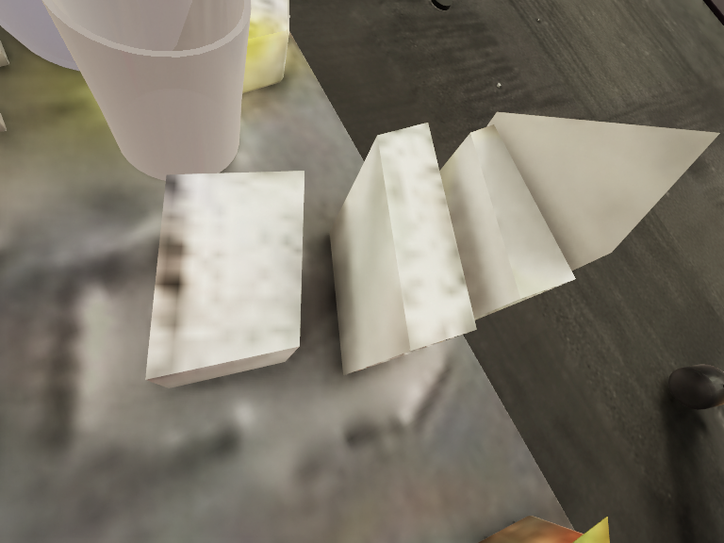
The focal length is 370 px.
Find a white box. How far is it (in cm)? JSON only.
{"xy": [514, 188], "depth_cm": 16.9}
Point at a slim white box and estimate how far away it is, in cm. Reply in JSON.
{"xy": [391, 236], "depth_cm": 14.7}
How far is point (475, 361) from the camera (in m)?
0.247
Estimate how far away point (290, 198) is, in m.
0.184
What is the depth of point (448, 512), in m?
0.210
